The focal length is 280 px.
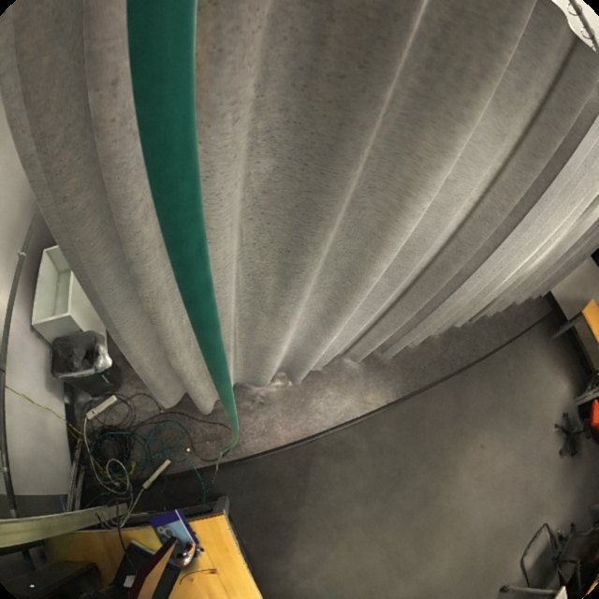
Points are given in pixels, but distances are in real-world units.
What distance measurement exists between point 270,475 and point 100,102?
1997mm

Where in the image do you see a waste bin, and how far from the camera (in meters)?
(88,362), 1.409 meters

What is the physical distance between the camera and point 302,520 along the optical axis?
1490 mm

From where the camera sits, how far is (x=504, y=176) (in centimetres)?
81.0

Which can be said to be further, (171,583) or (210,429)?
(210,429)

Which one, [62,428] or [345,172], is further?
[62,428]

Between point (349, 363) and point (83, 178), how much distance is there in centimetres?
215.0

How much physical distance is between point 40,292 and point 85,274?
1.374 metres

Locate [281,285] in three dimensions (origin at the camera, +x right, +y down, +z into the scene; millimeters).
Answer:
(-61, -45, 951)

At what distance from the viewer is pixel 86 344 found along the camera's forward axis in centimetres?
141.0

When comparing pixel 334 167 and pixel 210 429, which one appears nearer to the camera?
pixel 334 167

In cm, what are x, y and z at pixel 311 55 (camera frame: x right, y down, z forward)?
(2.1, -43.8, 37.9)

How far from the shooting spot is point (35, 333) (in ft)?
3.967

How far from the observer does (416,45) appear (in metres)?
0.387

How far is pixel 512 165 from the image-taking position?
0.762m

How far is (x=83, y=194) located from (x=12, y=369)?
1310 mm

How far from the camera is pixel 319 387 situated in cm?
206.9

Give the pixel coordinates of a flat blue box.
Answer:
[170, 522]

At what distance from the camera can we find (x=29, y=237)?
46.33 inches
